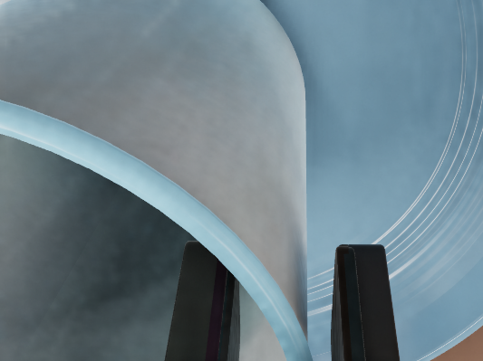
Input: I'm aiming for point [468, 147]: left or right from here?
Output: Right
Input: How far laterally do the gripper fingers have to travel to be aligned with point [319, 148]?
Output: Right by 8 millimeters
Input: Point [247, 325] — how far ahead of the fingertips along the approach axis?
Output: 19 millimeters
